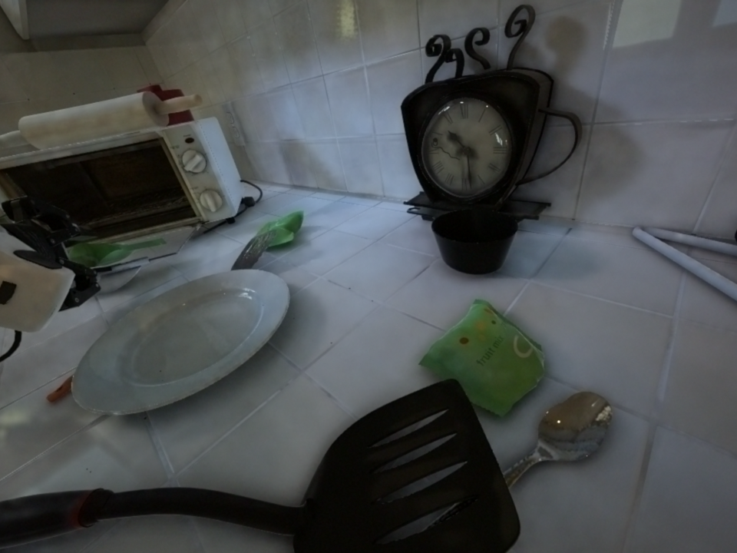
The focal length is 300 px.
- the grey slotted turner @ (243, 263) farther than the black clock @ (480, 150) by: 0.072 m
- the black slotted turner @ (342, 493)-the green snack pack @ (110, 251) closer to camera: the black slotted turner
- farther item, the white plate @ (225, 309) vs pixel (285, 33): pixel (285, 33)
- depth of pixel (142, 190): 0.760 m
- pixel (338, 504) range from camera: 0.159 m
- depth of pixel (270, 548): 0.166 m
